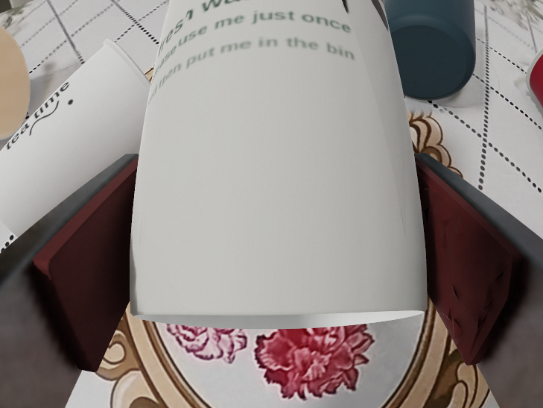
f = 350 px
The straight-line distance between the white paper cup at <313, 130> and the spot at pixel <318, 32> is 18mm.
The straight-line distance between the spot at pixel <400, 90> and the spot at pixel <11, 58> is 276mm.
The straight-line distance between the spot at pixel <4, 51> and the spot at pixel <29, 161> is 153mm.
The straight-line distance between the spot at pixel <77, 71> and the spot at pixel <337, 14> is 135mm.
The camera's distance to the spot at pixel <29, 161> comes out to 124mm.
The estimated depth of the white paper cup at <313, 130> from the camera is 44mm.
From where the picture was taken, the spot at pixel <4, 51> is about 193mm away.
